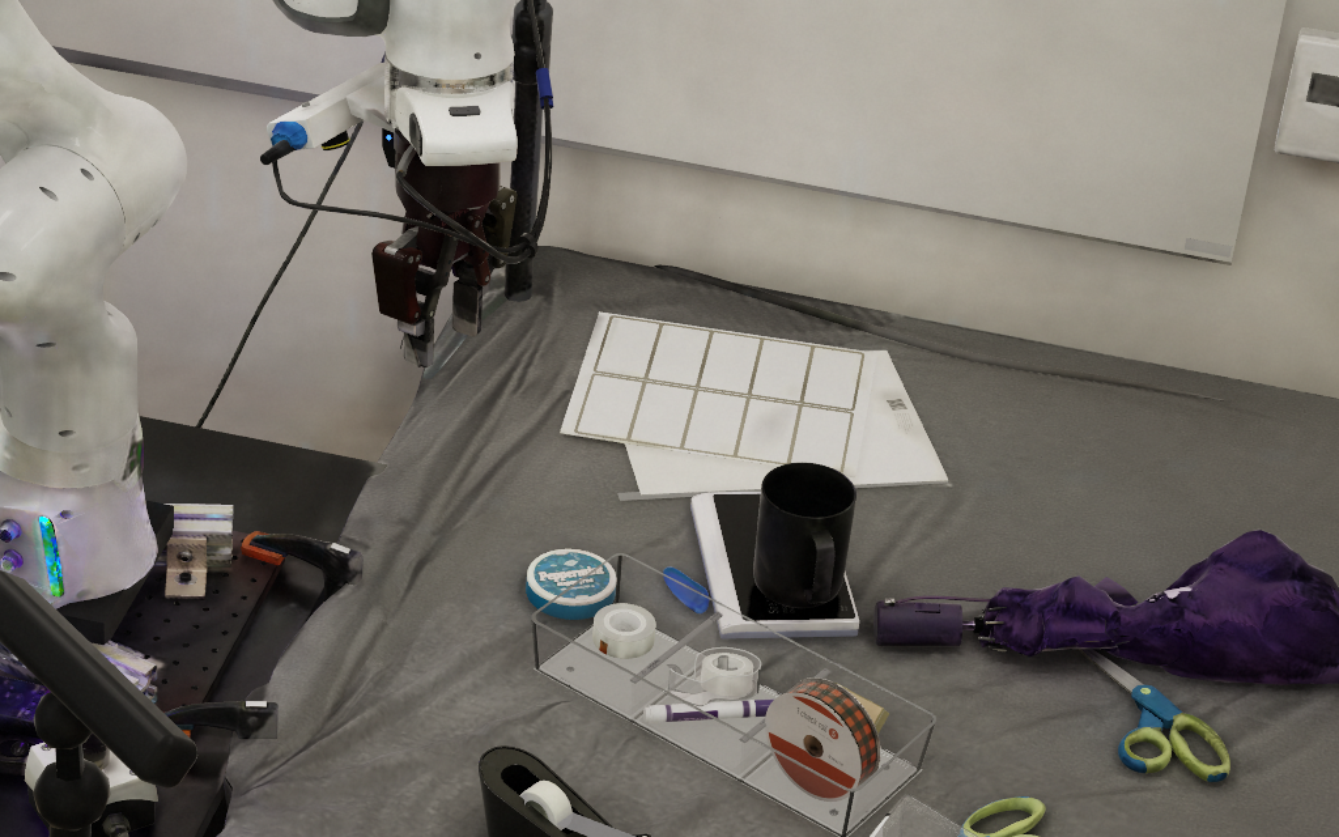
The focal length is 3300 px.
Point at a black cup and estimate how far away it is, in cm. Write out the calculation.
Location: (804, 578)
Edges: (797, 608), (811, 463)
Span in the image = sqrt((811 - 797)^2 + (608 - 463)^2) = 146 px
Physical span: about 12.6 cm
Depth = focal length * physical span / span in the image = 3300 * 12.6 / 146 = 284.8 cm
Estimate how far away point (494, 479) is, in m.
3.016
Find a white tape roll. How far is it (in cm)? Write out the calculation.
Location: (623, 646)
Edges: (593, 628), (655, 634)
Span in the image = sqrt((655 - 593)^2 + (634 - 628)^2) = 62 px
Physical span: about 5.3 cm
Depth = focal length * physical span / span in the image = 3300 * 5.3 / 62 = 282.1 cm
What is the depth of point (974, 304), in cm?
328.0
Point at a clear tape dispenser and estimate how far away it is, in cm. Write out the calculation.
Location: (731, 680)
Edges: (668, 682), (760, 669)
Span in the image = sqrt((760 - 668)^2 + (682 - 669)^2) = 93 px
Physical span: about 7.8 cm
Depth = focal length * physical span / span in the image = 3300 * 7.8 / 93 = 276.8 cm
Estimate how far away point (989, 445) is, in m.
3.127
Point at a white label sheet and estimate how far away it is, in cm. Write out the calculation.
Location: (825, 396)
Edges: (579, 372), (866, 415)
Span in the image = sqrt((866 - 579)^2 + (415 - 372)^2) = 290 px
Physical span: about 27.8 cm
Depth = focal length * physical span / span in the image = 3300 * 27.8 / 290 = 316.3 cm
